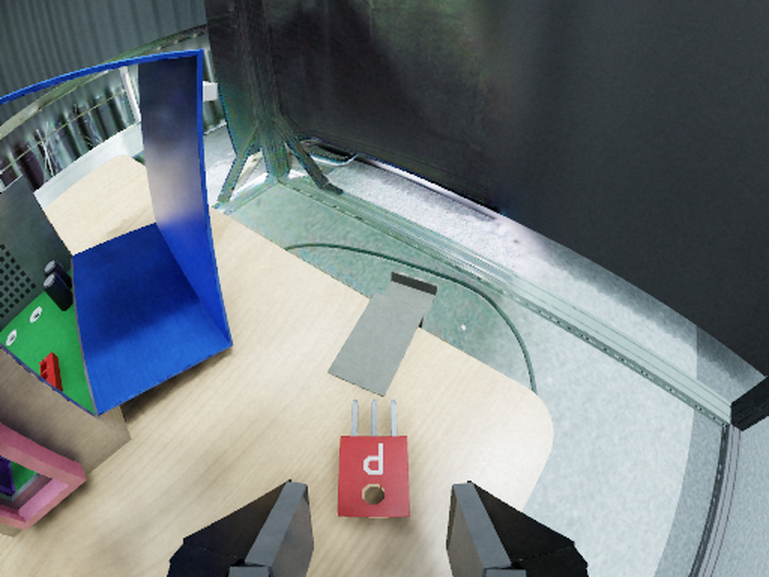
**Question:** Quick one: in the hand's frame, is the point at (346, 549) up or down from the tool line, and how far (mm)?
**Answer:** The TCP, moving up or down in the end effector's frame to center on the point at (346, 549), needs to go 28mm down.

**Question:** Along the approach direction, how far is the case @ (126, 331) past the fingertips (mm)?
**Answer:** 52mm in the pointing direction.

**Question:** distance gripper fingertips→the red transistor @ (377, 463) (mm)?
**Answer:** About 28mm from the red transistor @ (377, 463).

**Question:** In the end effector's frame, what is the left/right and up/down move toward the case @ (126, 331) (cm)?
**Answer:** The gripper should go 13.6cm to the left and 4.9cm up.

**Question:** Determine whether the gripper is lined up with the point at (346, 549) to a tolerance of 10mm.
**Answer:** No

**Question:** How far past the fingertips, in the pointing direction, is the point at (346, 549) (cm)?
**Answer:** That'd be 1.5cm.

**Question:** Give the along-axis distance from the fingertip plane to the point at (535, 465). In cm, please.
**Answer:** The point at (535, 465) is 3.3cm ahead.

